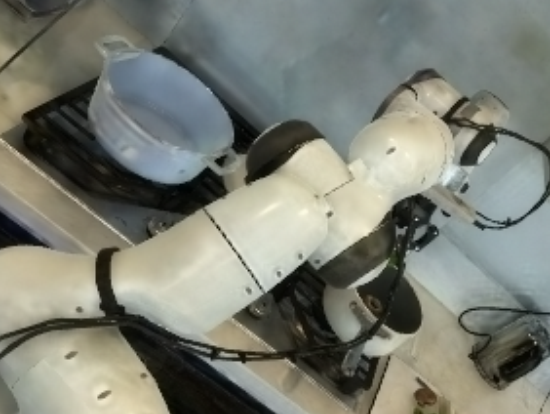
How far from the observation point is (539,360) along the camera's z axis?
142.2cm

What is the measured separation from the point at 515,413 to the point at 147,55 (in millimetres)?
1204

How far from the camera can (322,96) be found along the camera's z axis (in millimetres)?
1522

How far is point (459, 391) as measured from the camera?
1447 millimetres

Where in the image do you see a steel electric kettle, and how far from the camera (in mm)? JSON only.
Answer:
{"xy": [527, 342], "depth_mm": 1468}

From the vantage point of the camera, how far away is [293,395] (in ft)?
3.72

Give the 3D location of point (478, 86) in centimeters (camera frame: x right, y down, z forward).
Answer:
(45.2, -26.6, 138.6)

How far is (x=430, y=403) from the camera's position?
1.29 meters

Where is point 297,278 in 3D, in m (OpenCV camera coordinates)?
(0.048, 0.146, 1.295)

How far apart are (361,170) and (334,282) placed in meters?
0.14

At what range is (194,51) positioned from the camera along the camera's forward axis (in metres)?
1.58

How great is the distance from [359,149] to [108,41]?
2.069 feet

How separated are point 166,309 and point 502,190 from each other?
42.80 inches

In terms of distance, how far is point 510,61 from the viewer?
134.0 cm

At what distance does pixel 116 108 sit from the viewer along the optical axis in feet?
3.73
